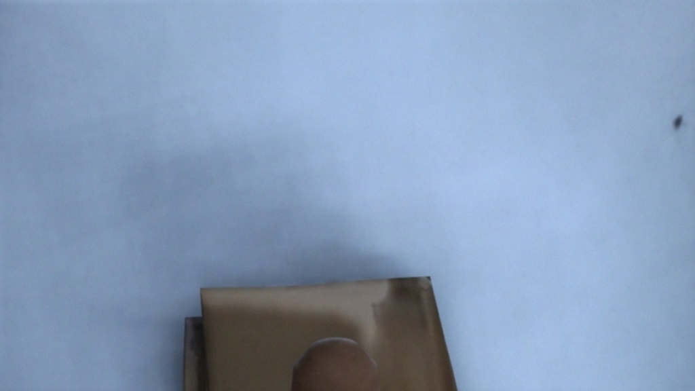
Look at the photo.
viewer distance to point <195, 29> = 16.5 cm.
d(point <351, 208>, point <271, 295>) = 3.8 cm.
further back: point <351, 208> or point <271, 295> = Point <351, 208>.
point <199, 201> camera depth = 17.5 cm.
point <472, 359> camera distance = 18.7 cm.
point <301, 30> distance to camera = 16.5 cm.
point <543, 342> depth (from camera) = 18.6 cm.
